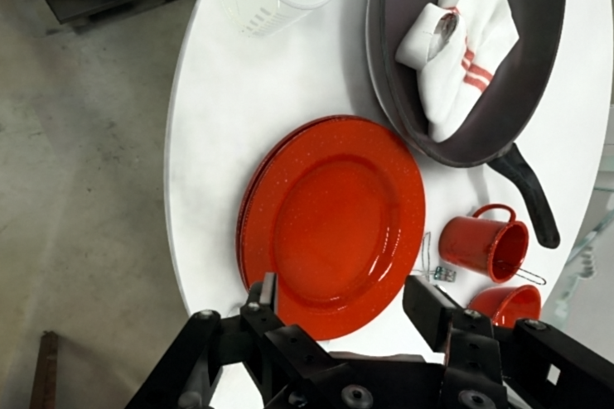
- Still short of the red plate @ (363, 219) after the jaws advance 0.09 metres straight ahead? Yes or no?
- Yes
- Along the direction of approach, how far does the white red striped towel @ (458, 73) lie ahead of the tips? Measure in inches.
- Approx. 10.1 inches
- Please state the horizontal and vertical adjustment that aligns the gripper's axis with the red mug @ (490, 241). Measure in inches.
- Right 9.6 inches; down 1.6 inches
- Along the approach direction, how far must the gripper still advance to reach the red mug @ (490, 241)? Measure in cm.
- Approx. 24.1 centimetres
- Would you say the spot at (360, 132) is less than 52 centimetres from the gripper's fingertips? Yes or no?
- Yes
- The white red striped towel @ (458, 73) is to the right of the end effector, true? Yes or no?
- Yes
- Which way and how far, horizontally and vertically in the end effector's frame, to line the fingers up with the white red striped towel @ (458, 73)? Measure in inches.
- Right 6.9 inches; up 6.6 inches
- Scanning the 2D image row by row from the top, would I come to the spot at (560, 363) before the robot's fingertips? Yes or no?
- No
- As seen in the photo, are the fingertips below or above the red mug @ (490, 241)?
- Below
